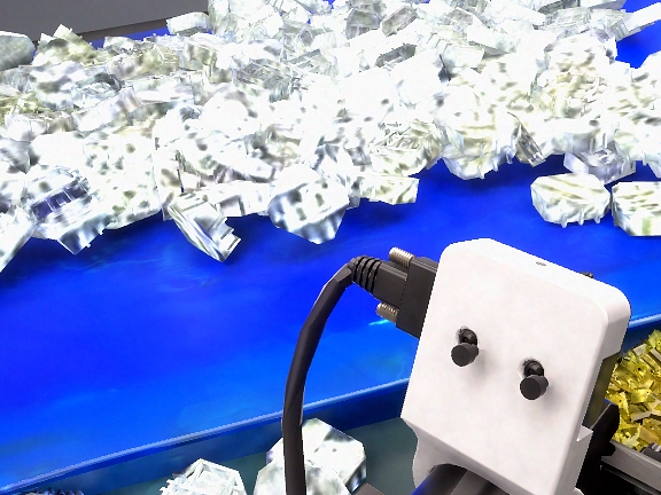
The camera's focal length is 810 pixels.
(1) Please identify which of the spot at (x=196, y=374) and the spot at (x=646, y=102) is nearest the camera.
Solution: The closer one is the spot at (x=196, y=374).
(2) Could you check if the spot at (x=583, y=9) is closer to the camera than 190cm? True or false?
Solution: true
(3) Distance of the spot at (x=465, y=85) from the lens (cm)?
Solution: About 65.4cm.
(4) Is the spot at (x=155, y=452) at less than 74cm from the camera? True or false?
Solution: true
